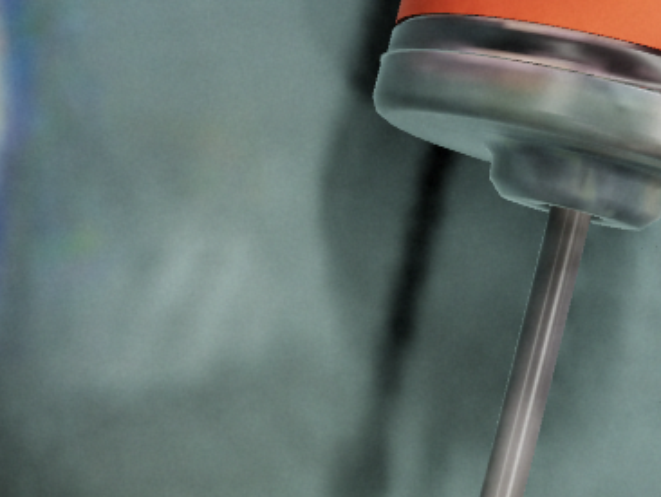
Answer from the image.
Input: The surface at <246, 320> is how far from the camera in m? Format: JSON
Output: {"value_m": 0.142}
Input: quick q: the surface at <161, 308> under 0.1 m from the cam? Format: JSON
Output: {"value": false}
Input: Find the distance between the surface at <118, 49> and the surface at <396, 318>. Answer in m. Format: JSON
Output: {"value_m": 0.038}
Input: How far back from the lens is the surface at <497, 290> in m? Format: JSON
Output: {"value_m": 0.157}
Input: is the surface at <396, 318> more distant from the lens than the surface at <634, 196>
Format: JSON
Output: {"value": true}
